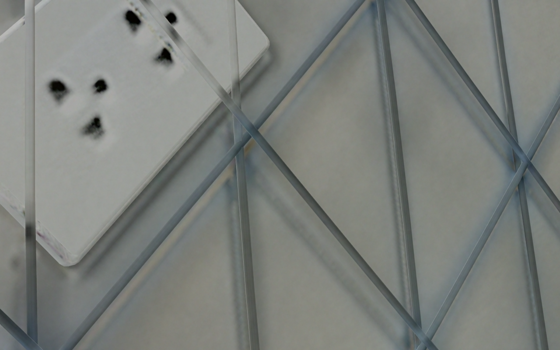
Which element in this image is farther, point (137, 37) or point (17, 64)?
point (137, 37)

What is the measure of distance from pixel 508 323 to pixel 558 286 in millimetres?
42

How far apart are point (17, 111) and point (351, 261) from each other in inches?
5.65

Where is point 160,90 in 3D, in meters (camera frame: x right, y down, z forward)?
(-0.041, -0.029, 0.313)

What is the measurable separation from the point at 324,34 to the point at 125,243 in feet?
0.41

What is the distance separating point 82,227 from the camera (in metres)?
0.29

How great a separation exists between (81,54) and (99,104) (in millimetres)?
17

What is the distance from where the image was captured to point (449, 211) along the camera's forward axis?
15.65 inches

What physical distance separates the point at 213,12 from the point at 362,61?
0.08m

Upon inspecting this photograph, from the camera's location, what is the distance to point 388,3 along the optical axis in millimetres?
399

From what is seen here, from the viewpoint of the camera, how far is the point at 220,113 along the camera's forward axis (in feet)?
1.10

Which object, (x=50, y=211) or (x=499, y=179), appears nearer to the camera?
(x=50, y=211)

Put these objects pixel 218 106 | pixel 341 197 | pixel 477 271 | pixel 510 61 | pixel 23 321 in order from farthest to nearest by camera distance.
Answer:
pixel 510 61 > pixel 477 271 > pixel 341 197 > pixel 218 106 > pixel 23 321

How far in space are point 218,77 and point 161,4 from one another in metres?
0.03

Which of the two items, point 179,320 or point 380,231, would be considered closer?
point 179,320

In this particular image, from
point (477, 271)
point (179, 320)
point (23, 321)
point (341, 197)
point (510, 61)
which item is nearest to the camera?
point (23, 321)

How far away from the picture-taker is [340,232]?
1.125 ft

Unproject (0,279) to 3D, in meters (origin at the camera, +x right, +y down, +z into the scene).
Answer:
(-0.084, 0.031, 0.276)

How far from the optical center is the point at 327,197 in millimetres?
358

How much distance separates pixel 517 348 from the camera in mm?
407

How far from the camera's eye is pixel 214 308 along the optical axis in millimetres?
318

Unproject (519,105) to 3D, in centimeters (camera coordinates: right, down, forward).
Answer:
(11.4, -3.3, 44.0)

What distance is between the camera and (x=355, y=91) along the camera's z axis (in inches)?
14.85
